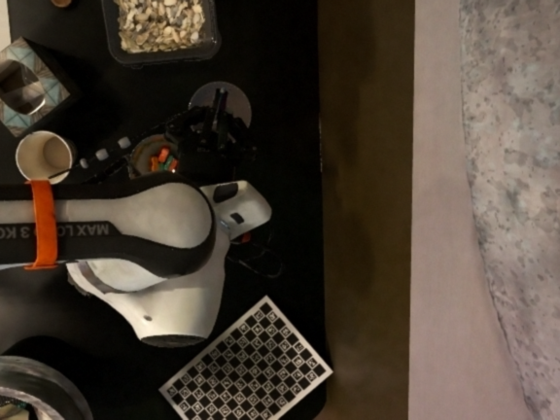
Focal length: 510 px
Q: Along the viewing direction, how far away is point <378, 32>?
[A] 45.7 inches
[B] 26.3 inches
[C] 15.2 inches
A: B
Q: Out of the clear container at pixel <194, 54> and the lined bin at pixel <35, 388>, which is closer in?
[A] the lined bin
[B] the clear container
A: A
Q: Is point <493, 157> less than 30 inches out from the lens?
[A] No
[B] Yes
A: B
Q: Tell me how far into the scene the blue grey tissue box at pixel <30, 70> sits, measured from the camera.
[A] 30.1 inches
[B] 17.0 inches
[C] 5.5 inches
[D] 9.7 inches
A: A
